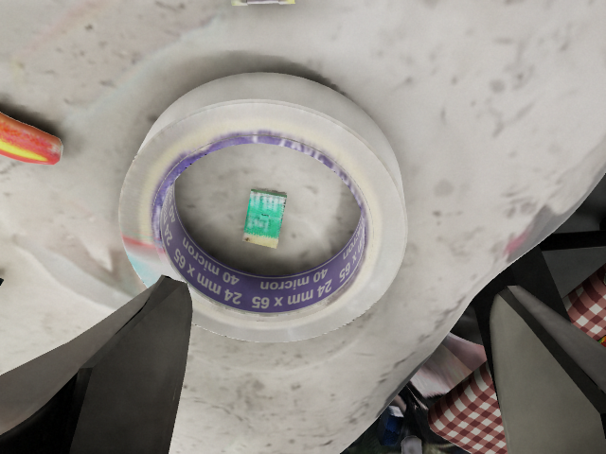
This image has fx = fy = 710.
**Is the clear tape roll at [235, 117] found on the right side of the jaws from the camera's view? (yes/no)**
No

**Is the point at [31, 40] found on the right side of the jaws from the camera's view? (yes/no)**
No

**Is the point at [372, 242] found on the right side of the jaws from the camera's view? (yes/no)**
Yes

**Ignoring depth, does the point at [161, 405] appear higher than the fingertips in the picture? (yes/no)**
No.

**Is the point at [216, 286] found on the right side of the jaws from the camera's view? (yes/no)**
No

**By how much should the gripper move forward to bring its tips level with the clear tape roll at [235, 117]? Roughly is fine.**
Roughly 9 cm ahead of the tips.

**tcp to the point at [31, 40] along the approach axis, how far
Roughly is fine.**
Still 12 cm.

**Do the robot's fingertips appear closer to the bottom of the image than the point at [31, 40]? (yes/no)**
Yes.

